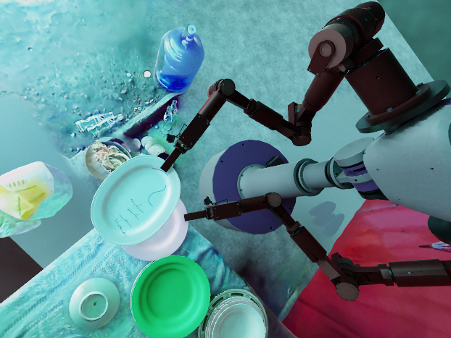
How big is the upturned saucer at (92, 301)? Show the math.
Physical size ~ 13.6 cm
Edge pixels: (77, 287), (110, 319)
Apparent size = sqrt((110 - 77)**2 + (319 - 287)**2) = 46 px
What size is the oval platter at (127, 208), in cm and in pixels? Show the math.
Physical size ~ 23.6 cm
Edge pixels: (100, 235), (165, 171)
Apparent size = sqrt((165 - 100)**2 + (235 - 171)**2) = 91 px
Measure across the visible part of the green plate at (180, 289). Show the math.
Physical size ~ 23.9 cm
Edge pixels: (131, 296), (210, 296)
Apparent size = 210 - 131 = 79 px
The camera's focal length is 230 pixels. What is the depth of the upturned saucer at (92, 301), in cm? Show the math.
Distance = focal length * physical size / apparent size = 230 * 13.6 / 46 = 68.0 cm
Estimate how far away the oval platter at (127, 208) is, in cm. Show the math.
Distance = focal length * physical size / apparent size = 230 * 23.6 / 91 = 59.6 cm
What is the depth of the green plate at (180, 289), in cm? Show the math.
Distance = focal length * physical size / apparent size = 230 * 23.9 / 79 = 69.6 cm
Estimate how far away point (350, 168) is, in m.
0.716
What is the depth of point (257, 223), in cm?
132.5
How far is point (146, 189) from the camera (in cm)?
65.6
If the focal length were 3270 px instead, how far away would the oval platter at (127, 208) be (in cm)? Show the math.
Distance = focal length * physical size / apparent size = 3270 * 23.6 / 91 = 848.0 cm
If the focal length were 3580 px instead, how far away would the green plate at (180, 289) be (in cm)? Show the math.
Distance = focal length * physical size / apparent size = 3580 * 23.9 / 79 = 1083.1 cm
